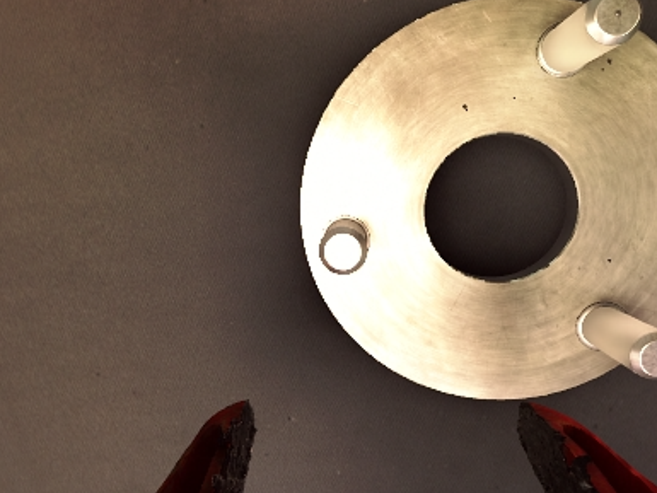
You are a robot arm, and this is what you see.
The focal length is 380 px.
What's nearer the camera in this picture, the surface at x=239, y=410 or the silver carrier plate at x=442, y=72?
Answer:
The surface at x=239, y=410
Is the surface at x=34, y=461 less than 40cm away from where the picture was taken? Return a boolean.
Answer:
True
The surface at x=149, y=198 is how far from the camera? Measure in centimeters. A rough figure will do.
Answer:
15cm
How far into the scene is the surface at x=154, y=226, counting from the camera? Measure in centimeters. A rough figure will do.
Answer:
15cm
The surface at x=284, y=147 — depth? Measure in centimeters. A rough figure will do.
Answer:
14cm
Depth reading at the surface at x=340, y=282? Measure in centimeters. A rough figure will do.
Answer:
14cm
What's the depth to the surface at x=366, y=427? Measure in centimeters. A rough figure will do.
Answer:
15cm
